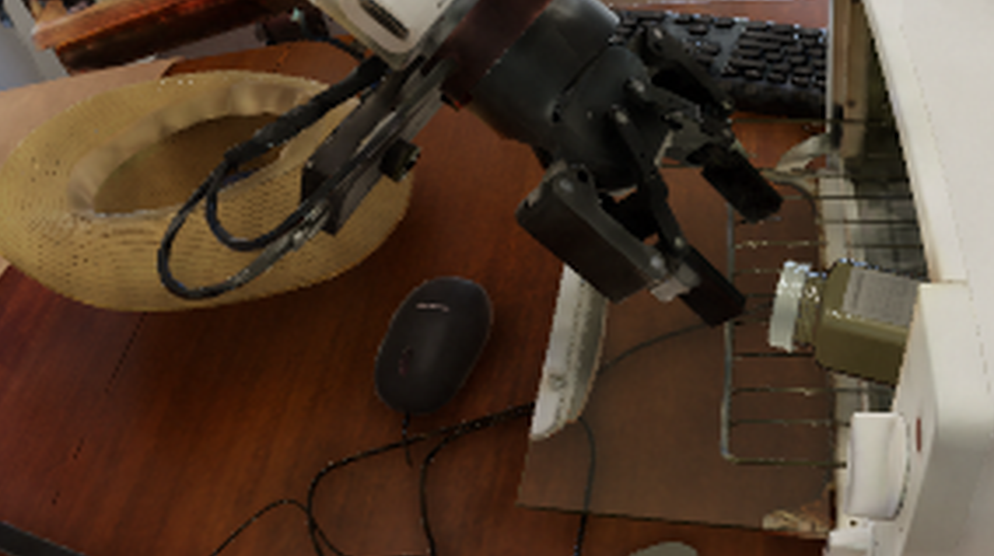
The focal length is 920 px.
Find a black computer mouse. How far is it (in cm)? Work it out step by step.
Pixel: (435, 365)
Endpoints: (384, 339), (461, 385)
Size in the image = √((461 - 384)² + (385 - 339)²) = 90 px
Physical size ≈ 5.5 cm
Depth = focal length · physical size / size in the image = 920 · 5.5 / 90 = 56.2 cm
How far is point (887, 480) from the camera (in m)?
0.291
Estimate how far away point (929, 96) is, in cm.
32.9
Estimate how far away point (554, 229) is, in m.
0.349
